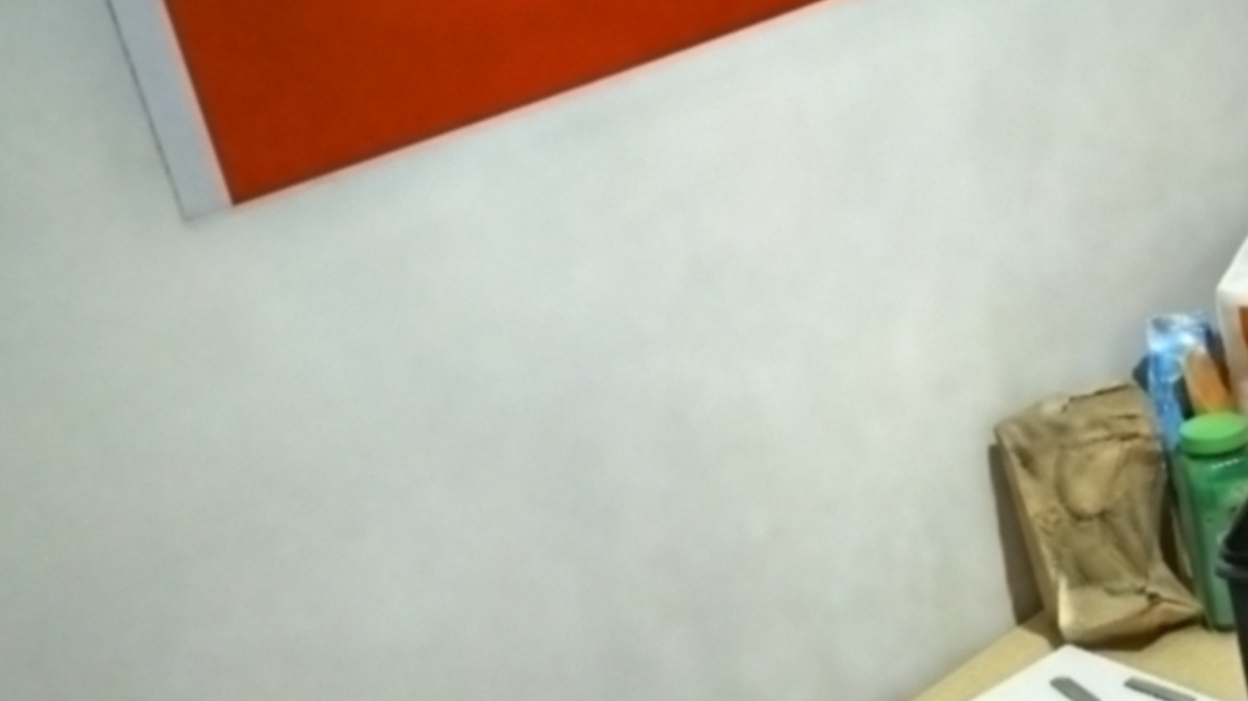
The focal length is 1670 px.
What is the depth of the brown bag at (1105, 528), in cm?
159.0
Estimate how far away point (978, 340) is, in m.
1.62
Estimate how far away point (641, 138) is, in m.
1.36
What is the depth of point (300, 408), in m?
1.19
